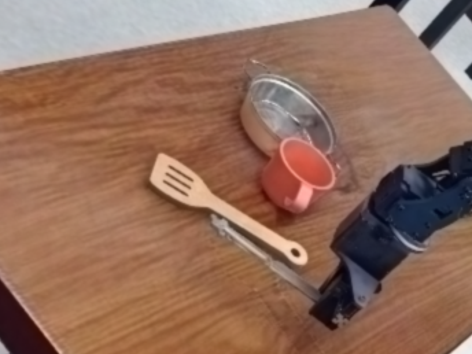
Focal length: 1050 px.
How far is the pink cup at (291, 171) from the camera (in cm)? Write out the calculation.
True span ≈ 5.4 cm
Edges: (274, 154), (318, 198)
Span in pixels = sqrt((318 - 274)^2 + (198 - 154)^2) = 62 px
Distance = focal length * true span / span in pixels = 1050 * 5.4 / 62 = 91.5 cm
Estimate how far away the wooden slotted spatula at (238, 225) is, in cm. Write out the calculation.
True span ≈ 15.0 cm
Edges: (151, 167), (301, 267)
Span in pixels = sqrt((301 - 151)^2 + (267 - 167)^2) = 180 px
Distance = focal length * true span / span in pixels = 1050 * 15.0 / 180 = 87.5 cm
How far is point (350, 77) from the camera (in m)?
1.173
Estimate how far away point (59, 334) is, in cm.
70.2
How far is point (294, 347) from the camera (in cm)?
84.4
